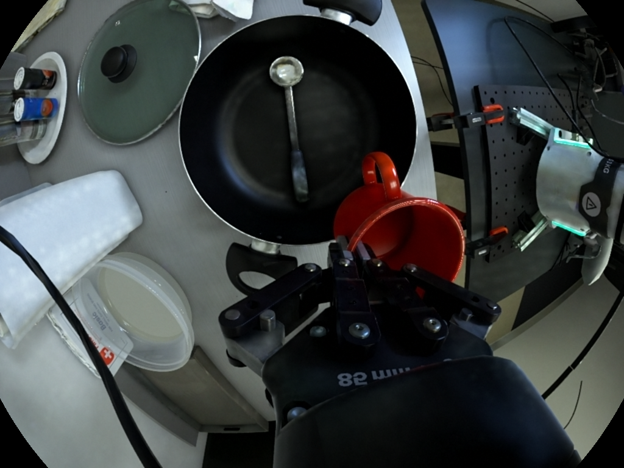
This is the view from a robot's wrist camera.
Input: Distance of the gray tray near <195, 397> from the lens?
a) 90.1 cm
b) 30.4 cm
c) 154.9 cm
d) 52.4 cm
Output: d
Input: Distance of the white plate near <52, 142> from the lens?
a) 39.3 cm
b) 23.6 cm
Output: b
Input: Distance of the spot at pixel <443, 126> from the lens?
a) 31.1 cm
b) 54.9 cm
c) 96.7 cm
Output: a
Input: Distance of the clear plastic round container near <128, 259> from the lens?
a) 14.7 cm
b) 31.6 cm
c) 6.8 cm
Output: b
